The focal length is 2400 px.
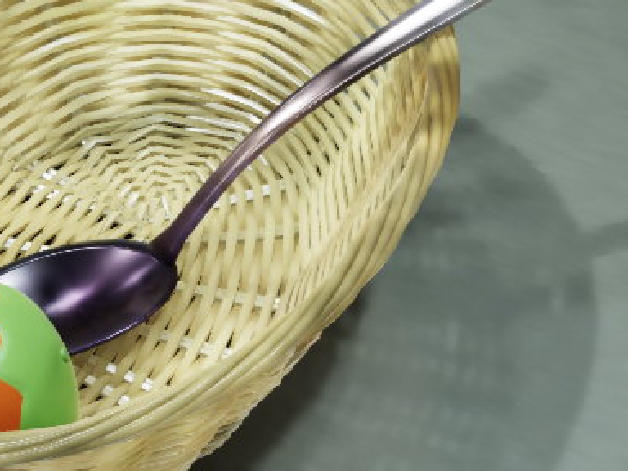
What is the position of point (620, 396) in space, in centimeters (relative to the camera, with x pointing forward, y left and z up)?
(55.9, -7.1, -3.7)

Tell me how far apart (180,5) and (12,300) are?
155 mm

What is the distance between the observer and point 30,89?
2.062ft

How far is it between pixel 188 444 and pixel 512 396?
9.8cm

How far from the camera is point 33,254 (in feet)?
1.898

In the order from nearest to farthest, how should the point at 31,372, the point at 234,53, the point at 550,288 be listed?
the point at 31,372
the point at 550,288
the point at 234,53

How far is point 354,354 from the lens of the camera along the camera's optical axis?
57.1 cm

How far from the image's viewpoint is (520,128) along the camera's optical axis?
65.2 cm

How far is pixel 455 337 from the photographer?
0.577 meters

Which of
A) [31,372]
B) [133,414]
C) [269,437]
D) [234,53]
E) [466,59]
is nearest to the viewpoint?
[133,414]

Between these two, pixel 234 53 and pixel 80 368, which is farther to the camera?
pixel 234 53

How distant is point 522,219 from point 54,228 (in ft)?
0.392

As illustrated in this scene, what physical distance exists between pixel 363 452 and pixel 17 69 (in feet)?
0.502

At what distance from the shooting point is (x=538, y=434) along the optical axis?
548 millimetres

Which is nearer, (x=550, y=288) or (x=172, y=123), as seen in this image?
(x=550, y=288)

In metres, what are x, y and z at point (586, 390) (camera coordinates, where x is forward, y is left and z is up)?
(0.561, -0.064, -0.036)

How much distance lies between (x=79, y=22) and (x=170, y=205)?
0.060m

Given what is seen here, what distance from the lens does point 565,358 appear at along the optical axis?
1.872ft

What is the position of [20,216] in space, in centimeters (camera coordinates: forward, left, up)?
(60.7, 7.4, 0.5)

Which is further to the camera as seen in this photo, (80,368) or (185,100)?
(185,100)

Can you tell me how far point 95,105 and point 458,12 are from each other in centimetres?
11.5

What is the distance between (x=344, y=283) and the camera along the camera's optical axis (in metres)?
0.495

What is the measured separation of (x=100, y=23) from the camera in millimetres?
640
